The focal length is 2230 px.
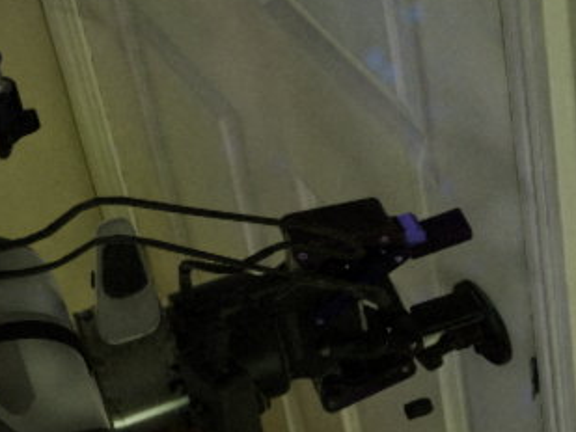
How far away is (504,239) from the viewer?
4.746 feet

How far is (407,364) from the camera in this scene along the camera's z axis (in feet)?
4.26

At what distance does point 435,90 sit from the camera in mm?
1432

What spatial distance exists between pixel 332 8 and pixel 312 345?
0.34 meters

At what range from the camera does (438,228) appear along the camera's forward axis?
1.25 metres

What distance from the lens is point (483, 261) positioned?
1499mm

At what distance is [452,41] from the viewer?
137.3 centimetres

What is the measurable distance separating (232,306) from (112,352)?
105 millimetres

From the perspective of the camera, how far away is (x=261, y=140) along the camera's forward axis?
1830 millimetres

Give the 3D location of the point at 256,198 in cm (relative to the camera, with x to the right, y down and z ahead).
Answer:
(-2.7, -1.5, 192.4)

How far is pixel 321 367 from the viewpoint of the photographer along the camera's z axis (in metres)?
1.28

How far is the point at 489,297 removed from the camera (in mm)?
1521

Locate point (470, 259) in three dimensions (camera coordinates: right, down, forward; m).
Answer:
(0.125, 0.030, 1.520)

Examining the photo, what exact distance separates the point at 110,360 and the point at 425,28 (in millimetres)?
327

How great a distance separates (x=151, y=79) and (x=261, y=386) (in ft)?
2.98

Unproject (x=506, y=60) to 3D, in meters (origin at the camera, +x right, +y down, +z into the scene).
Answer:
(0.129, -0.092, 1.313)
